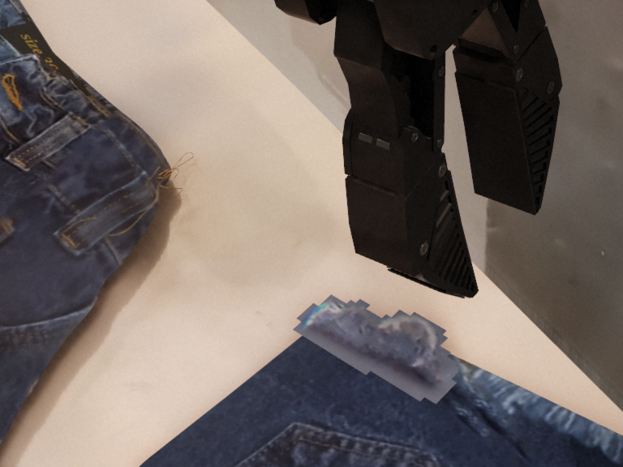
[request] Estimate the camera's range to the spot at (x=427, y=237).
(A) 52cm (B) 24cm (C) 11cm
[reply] A
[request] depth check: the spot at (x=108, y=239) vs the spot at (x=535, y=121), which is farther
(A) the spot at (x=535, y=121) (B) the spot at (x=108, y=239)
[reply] B
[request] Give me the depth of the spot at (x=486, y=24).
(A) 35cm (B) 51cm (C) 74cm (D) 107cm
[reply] B
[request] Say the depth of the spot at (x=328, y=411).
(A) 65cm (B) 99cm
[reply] A
